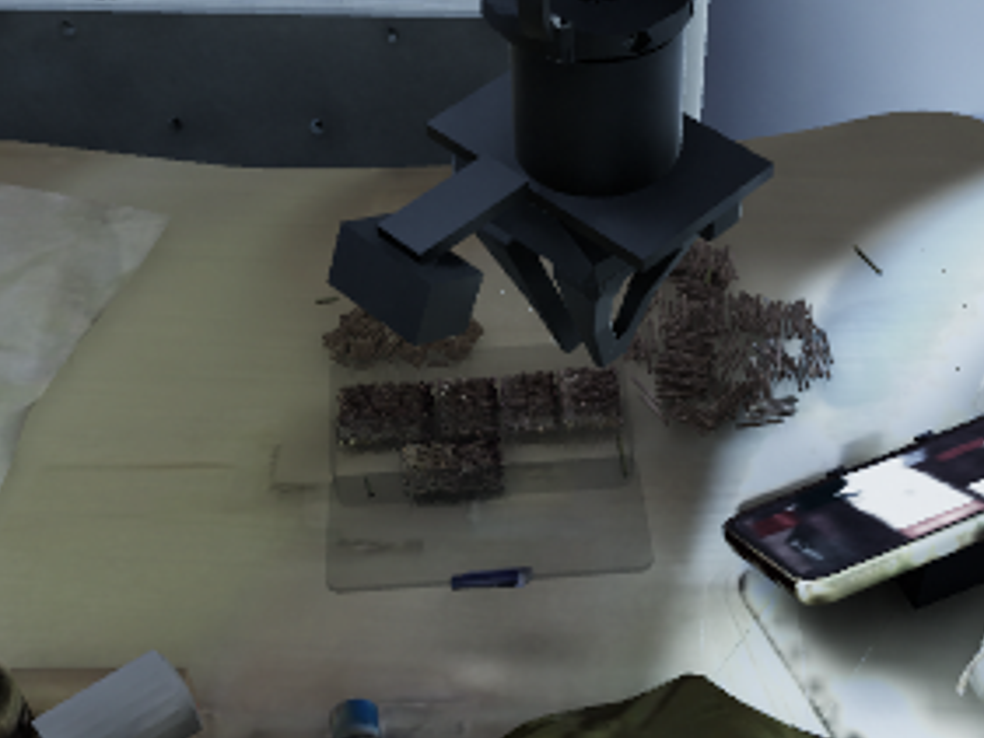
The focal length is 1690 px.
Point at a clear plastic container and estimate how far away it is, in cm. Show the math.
Position in the image: (432, 533)
Endpoints: (333, 478), (633, 458)
Size in the image = √((633 - 333)² + (478 - 458)²) = 301 px
Physical size ≈ 11.7 cm
Depth = focal length · physical size / size in the image = 1690 · 11.7 / 301 = 65.7 cm
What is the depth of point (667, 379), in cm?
70.3
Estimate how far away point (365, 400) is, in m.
0.702
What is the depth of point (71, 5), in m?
0.879
